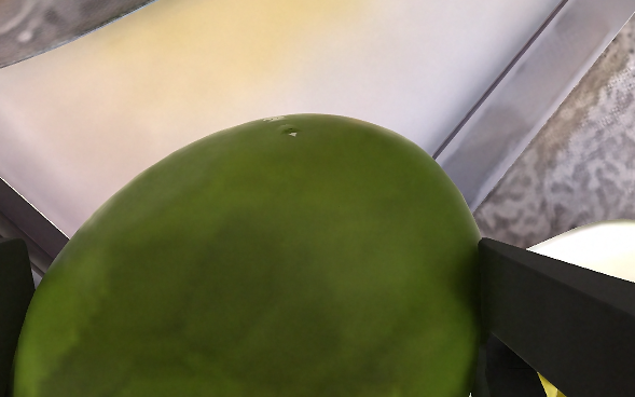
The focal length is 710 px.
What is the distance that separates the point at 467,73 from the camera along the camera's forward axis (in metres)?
0.275

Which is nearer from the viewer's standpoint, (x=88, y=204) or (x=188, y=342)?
(x=188, y=342)

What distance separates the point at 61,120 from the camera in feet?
0.872

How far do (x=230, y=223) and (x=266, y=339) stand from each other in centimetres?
1.3

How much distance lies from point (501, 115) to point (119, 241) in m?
0.209

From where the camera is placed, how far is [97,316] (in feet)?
0.251

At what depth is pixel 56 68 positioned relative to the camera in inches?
10.62

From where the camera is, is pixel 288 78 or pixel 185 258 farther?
pixel 288 78

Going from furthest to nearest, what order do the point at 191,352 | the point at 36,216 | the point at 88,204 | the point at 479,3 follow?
the point at 36,216
the point at 479,3
the point at 88,204
the point at 191,352

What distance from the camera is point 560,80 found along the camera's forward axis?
0.885ft

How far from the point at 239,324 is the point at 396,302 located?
0.017 metres

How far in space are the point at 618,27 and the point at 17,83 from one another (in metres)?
0.230

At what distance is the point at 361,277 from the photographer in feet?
0.252

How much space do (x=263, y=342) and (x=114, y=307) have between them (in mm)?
17

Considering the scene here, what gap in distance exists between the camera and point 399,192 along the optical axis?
3.24 inches

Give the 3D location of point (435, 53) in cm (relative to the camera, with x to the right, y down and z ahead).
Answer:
(4.5, -5.6, 27.6)

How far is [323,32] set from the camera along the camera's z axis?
0.906ft

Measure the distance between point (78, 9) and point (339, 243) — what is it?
9.05 inches

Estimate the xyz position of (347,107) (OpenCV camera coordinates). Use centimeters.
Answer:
(1.1, -3.5, 27.0)

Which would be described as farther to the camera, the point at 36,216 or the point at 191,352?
the point at 36,216

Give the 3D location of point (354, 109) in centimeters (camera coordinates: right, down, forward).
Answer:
(1.4, -3.4, 27.0)

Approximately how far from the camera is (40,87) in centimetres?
26.8

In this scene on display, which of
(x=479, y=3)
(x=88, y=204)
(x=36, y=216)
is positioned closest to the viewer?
(x=88, y=204)
